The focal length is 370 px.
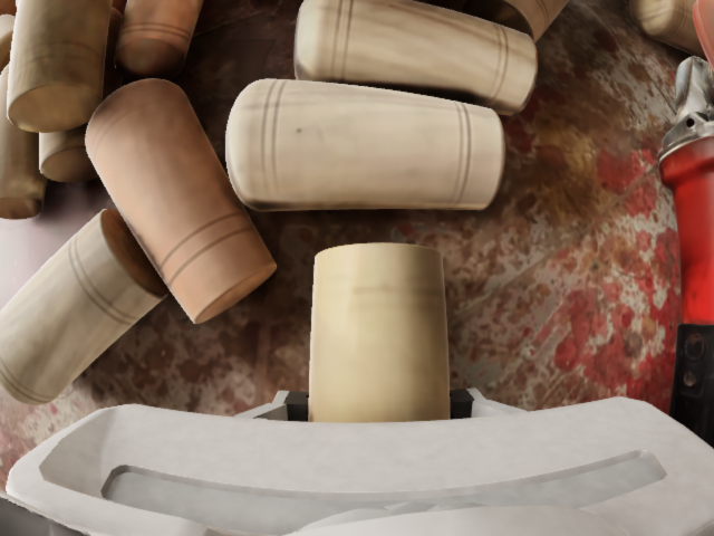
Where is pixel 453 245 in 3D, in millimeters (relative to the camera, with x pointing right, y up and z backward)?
(54, 13, -201)

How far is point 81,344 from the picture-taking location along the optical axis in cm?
14.9

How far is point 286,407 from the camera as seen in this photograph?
0.14m

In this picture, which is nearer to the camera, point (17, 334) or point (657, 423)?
point (657, 423)

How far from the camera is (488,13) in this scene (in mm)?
186

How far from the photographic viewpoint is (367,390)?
12.5cm

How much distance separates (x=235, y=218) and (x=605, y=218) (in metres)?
0.23

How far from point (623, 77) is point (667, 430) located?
282mm

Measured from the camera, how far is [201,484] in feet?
0.24

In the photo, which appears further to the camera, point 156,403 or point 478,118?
point 156,403

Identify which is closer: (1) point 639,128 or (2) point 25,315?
(2) point 25,315

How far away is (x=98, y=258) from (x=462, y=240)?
0.19m

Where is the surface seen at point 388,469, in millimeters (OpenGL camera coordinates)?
(8, -50, -81)

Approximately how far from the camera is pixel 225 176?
173 millimetres

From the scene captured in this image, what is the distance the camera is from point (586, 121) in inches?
8.35

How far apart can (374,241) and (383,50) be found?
10.2 cm

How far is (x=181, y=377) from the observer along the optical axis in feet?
0.63
